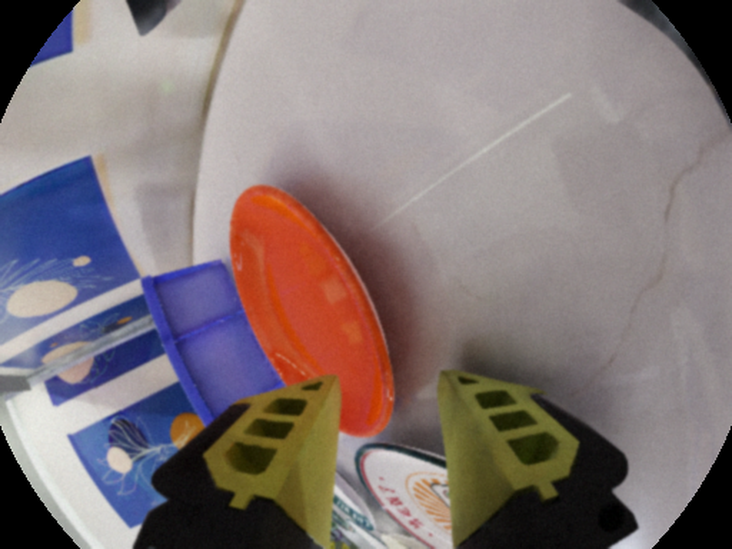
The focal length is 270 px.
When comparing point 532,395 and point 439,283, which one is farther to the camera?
point 439,283

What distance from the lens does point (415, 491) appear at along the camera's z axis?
14.6cm

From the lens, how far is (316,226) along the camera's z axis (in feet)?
0.296

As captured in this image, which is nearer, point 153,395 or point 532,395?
point 532,395

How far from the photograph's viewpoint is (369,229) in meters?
0.104

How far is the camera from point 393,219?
0.309 ft

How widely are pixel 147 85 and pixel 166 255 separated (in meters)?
0.419

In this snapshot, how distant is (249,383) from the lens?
0.832 ft

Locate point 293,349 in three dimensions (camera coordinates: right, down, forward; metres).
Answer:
(-0.053, 0.055, 0.191)

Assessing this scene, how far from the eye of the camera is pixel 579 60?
3.5cm

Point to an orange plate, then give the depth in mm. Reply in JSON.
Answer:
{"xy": [319, 313], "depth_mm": 143}

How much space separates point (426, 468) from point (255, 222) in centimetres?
17.2

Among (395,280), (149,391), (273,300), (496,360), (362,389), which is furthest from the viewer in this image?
(149,391)

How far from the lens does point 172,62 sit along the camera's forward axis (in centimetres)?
14.0

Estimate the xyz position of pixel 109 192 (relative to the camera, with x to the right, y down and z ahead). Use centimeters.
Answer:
(-31.7, -10.2, 22.0)

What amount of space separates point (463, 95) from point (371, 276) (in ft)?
0.253

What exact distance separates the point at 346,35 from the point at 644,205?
0.360 feet

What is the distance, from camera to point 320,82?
93 mm
